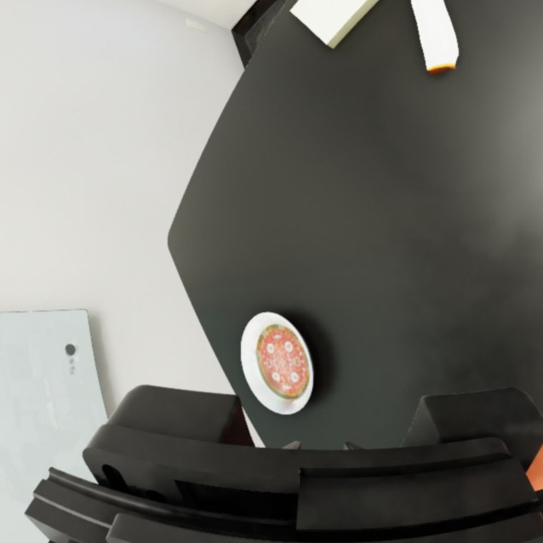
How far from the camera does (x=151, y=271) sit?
2.609 ft

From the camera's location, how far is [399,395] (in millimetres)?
198

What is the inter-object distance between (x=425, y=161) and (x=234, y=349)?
250 millimetres

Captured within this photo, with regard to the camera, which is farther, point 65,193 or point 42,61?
point 42,61

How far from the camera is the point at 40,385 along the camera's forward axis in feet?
1.66

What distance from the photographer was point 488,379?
6.05 inches

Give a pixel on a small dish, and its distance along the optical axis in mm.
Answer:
(290, 377), 269 mm

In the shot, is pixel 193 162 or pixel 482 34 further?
pixel 193 162

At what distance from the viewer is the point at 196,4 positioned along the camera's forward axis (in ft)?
4.52

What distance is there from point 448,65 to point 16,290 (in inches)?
30.39

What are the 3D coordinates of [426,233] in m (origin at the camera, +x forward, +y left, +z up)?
(0.182, -0.091, 0.022)

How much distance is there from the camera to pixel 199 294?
15.23 inches

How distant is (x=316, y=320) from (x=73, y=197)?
29.04 inches

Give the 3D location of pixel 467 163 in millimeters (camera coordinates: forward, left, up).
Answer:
(160, -109, 61)

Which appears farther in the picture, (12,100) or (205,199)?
(12,100)

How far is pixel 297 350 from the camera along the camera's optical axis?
0.26 meters

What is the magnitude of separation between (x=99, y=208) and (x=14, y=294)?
30.2 cm

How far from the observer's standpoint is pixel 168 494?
0.127ft
